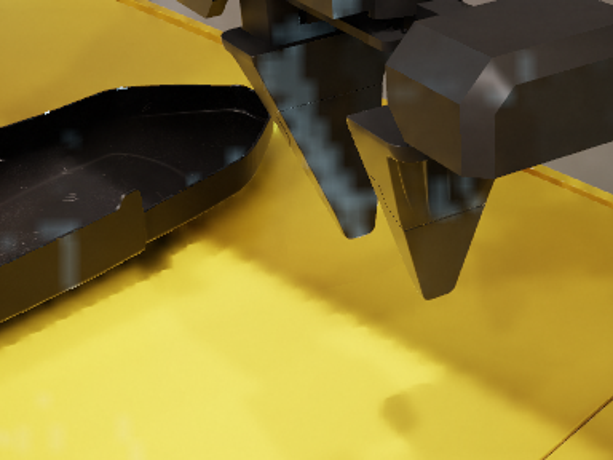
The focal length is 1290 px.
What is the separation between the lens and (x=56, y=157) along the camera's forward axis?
781 millimetres

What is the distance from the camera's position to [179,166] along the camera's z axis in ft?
2.583

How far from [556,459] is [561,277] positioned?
14.7 centimetres

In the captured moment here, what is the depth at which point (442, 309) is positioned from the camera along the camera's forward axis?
0.675 m

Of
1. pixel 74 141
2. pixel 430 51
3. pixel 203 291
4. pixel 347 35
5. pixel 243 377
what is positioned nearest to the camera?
pixel 430 51

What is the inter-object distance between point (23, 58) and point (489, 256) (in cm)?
39.5

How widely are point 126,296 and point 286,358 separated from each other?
0.325 ft

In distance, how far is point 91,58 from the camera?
3.047 feet

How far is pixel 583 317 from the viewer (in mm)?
671

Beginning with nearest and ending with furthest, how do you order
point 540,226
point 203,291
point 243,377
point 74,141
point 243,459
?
1. point 243,459
2. point 243,377
3. point 203,291
4. point 540,226
5. point 74,141

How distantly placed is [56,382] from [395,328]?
0.563 ft

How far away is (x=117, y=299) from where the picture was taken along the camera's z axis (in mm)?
678

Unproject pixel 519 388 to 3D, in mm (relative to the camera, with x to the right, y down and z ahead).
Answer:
(102, 76, 621)

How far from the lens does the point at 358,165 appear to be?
1.397 feet

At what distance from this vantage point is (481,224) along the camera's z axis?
74.6cm

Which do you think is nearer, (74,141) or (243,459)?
(243,459)

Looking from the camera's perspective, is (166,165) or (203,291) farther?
(166,165)

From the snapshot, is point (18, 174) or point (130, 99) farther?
point (130, 99)

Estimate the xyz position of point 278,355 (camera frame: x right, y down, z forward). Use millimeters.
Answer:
(-14, 62, 640)

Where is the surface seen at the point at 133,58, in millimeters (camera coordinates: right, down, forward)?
(-125, -124, 930)

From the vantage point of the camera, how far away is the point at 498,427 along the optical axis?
23.51 inches

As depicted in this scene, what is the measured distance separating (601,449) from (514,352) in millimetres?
77

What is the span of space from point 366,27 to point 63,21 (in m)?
0.666
